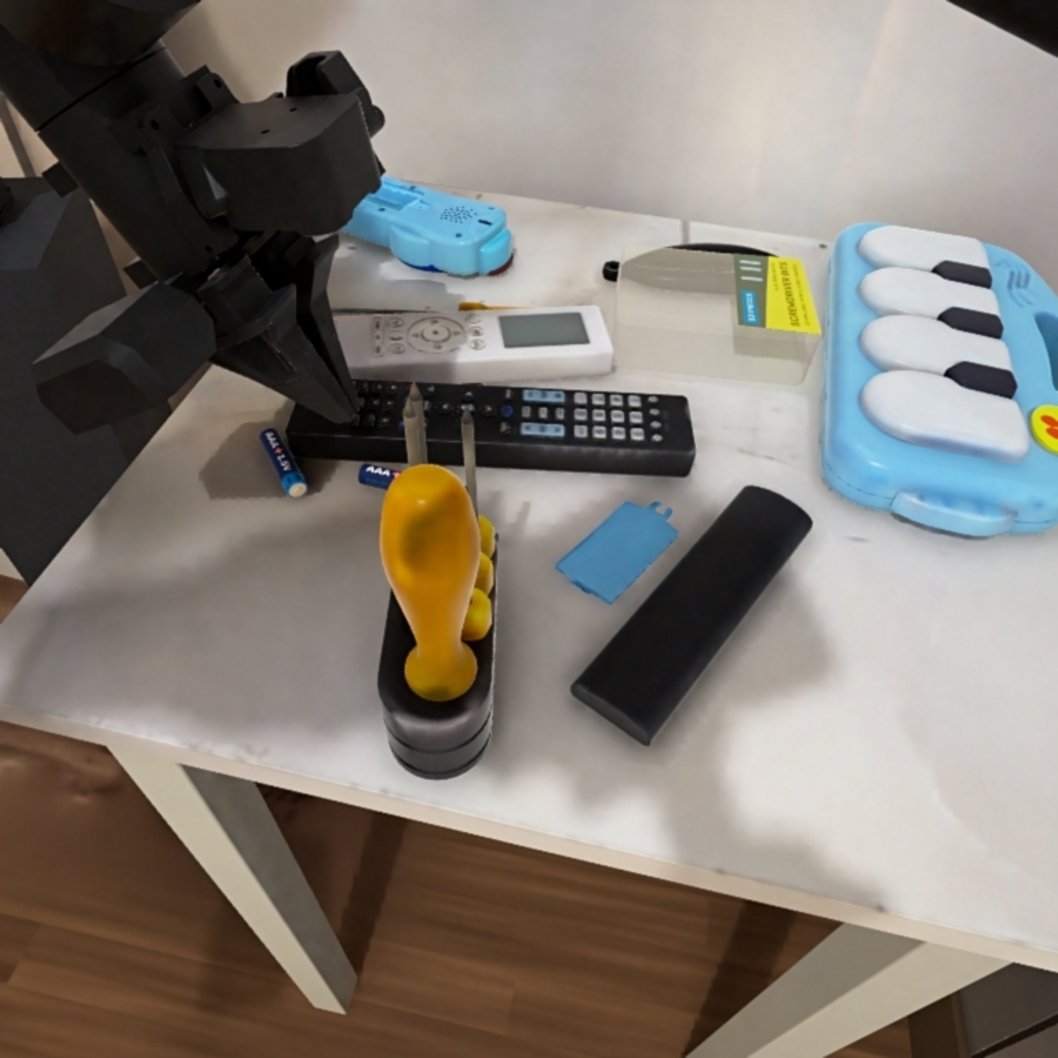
How wide must the gripper open to fit around the black elongated bar @ x=661, y=628? Answer in metres. No need to be exact.
~0.04 meters

What's the camera depth reading for the blue toy phone? Answer in metres. No need to be exact.
~0.53 meters

which of the large yellow screwdriver @ x=427, y=542 and the blue toy piano does the camera see from farther away
the blue toy piano

